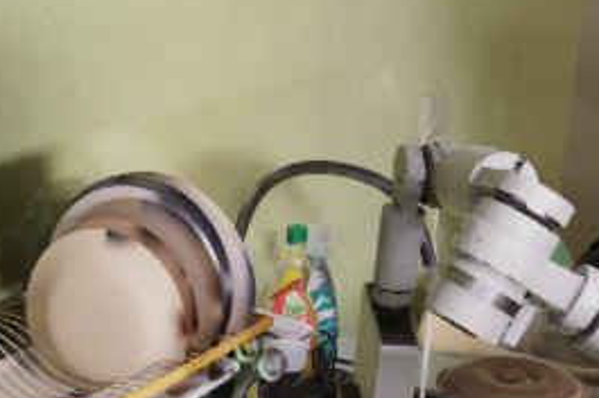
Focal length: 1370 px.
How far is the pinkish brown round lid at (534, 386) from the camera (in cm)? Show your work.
Actual span ≈ 25.8 cm
Opposite edges: (439, 386), (587, 386)
Apparent span = 587 - 439 = 148 px
Distance from the camera = focal length * actual span / apparent span = 1370 * 25.8 / 148 = 238.8 cm
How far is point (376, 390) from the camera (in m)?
1.46
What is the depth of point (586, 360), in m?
2.88
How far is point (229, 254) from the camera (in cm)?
148.7
